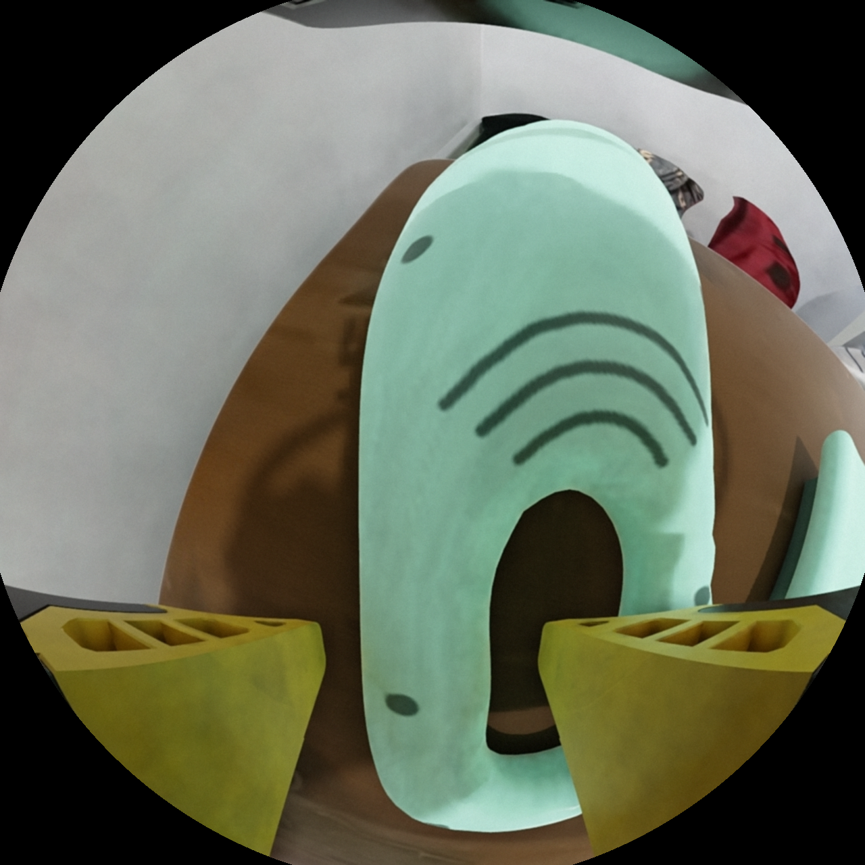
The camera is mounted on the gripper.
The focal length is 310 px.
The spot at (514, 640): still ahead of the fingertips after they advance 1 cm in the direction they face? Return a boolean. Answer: True
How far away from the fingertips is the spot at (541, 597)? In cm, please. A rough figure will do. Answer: 4 cm
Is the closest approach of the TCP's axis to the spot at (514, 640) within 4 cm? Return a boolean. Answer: True
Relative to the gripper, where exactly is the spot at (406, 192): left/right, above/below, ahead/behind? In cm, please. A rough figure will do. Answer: 2 cm left / 21 cm up / 9 cm forward
